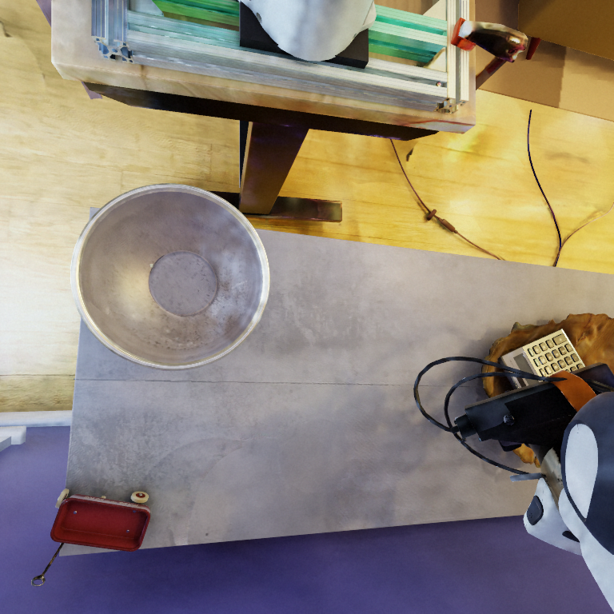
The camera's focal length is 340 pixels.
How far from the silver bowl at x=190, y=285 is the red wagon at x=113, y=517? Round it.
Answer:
Around 30 centimeters, point to point.
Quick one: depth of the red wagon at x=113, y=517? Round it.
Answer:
Around 42 centimeters.
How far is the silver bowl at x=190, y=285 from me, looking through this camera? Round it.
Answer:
That's 44 centimeters.
